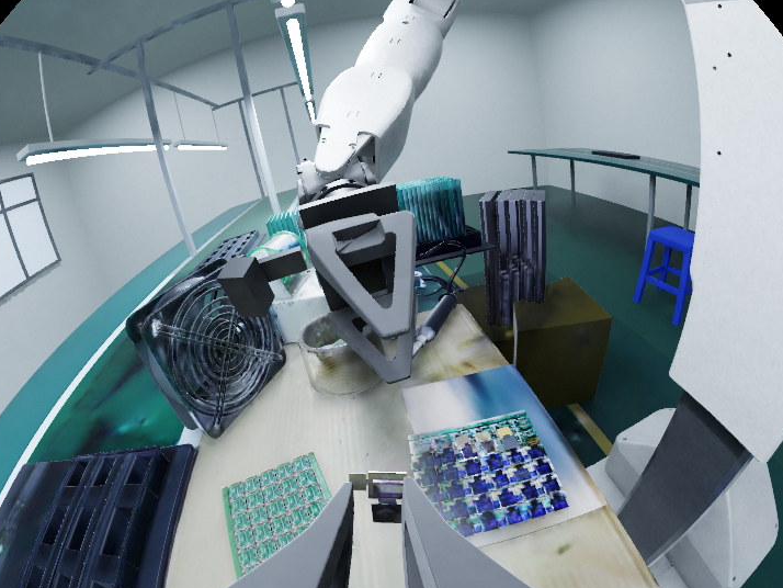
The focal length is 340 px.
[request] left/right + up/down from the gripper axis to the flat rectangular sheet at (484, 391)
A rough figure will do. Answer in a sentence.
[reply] It's 4 inches right and 3 inches down in the gripper's frame.
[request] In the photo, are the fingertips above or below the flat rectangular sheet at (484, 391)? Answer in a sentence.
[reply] The fingertips appear below the flat rectangular sheet at (484, 391) in the photo.
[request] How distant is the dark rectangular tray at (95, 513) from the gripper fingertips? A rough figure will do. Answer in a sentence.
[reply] From the end effector fingertips to the dark rectangular tray at (95, 513) it is 13 inches.
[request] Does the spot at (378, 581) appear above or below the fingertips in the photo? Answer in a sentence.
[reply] In the photo, the spot at (378, 581) is below the fingertips.
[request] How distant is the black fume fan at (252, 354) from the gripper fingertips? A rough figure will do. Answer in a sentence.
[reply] From the end effector fingertips to the black fume fan at (252, 354) it is 13 inches.
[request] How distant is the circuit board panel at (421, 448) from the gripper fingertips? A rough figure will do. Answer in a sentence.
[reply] From the end effector fingertips to the circuit board panel at (421, 448) it is 8 inches.
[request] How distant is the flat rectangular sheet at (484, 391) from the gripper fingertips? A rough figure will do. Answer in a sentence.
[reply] From the end effector fingertips to the flat rectangular sheet at (484, 391) it is 10 inches.
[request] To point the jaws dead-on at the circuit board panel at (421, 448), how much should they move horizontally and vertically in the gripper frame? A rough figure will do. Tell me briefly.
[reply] Go 1 inch to the right and 4 inches down.
